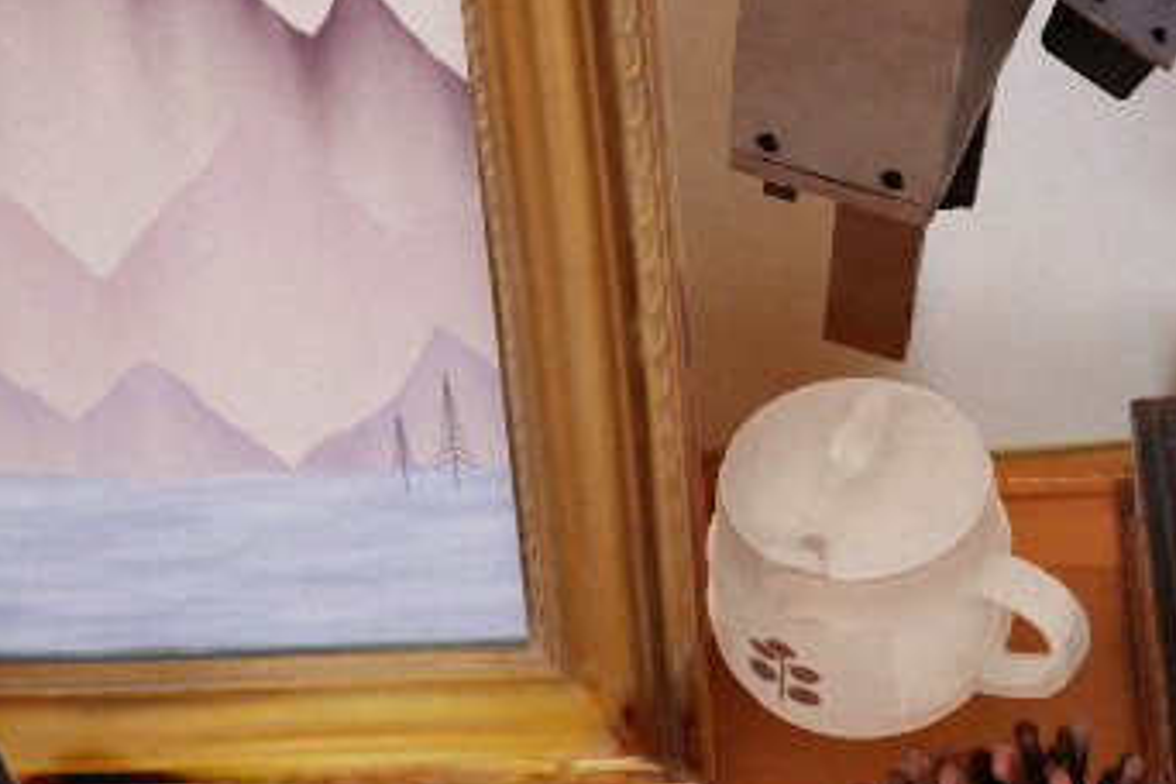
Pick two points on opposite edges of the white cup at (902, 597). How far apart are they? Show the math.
Actual span ≈ 10.3 cm
Opposite edges: (708, 607), (1068, 589)
Apparent span = √((1068 - 708)² + (607 - 589)²) = 360 px
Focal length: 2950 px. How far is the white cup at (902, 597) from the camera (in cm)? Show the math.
Distance = focal length · actual span / apparent span = 2950 · 10.3 / 360 = 84.4 cm
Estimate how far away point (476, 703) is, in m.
0.823
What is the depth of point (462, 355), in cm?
78.7
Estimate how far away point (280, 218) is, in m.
0.770
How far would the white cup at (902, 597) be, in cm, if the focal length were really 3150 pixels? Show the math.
Distance = focal length · actual span / apparent span = 3150 · 10.3 / 360 = 90.1 cm
